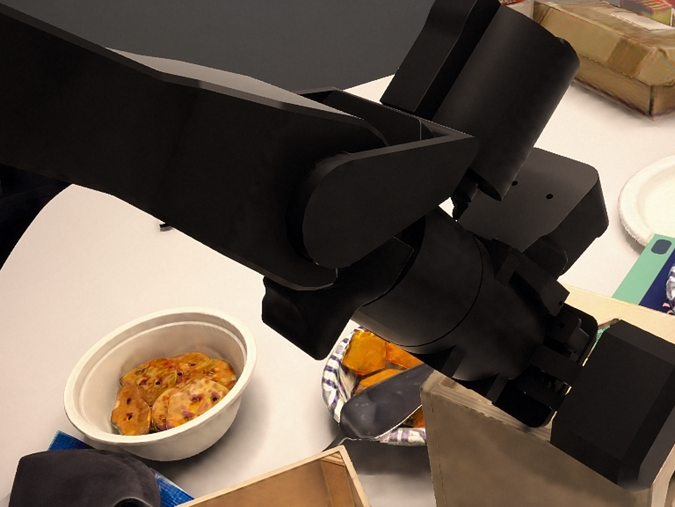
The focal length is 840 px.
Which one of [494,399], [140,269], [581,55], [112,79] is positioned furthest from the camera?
[581,55]

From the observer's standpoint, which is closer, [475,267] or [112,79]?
[112,79]

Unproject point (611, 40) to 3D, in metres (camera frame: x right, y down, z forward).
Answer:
(0.326, -0.252, 0.999)

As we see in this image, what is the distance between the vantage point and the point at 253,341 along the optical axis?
2.233ft

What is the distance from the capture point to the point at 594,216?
378 millimetres

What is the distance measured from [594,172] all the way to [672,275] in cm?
30.2

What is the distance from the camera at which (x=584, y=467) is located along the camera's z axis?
43.9cm

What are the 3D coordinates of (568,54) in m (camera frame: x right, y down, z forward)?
(0.086, -0.074, 0.314)

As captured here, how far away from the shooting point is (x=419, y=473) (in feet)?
2.038

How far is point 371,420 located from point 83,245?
48.5 centimetres

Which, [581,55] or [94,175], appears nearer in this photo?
[94,175]

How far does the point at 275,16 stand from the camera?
7.380ft

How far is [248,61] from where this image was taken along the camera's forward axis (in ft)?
7.509

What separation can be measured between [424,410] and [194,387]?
23.8cm

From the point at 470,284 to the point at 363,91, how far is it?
34.90 inches

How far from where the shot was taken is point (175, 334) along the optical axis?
734 millimetres

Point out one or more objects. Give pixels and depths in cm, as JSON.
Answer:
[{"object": "flat round snack", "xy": [163, 400], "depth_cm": 66.7}]

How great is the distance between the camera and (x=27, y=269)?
3.082ft
